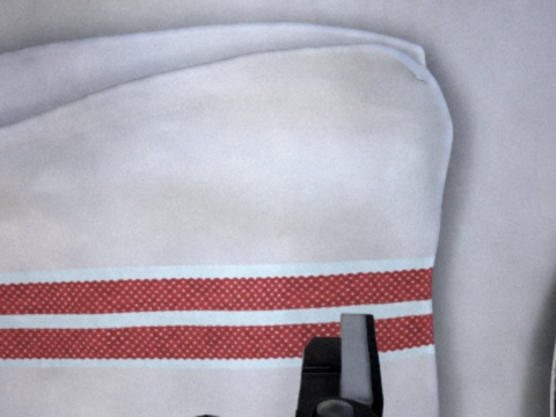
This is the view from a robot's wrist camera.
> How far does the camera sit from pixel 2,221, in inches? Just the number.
10.0
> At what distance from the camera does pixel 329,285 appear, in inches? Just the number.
9.8
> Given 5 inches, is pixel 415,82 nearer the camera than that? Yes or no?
No.
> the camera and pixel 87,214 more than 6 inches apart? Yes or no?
Yes.
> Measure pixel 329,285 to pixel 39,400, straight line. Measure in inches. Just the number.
3.8
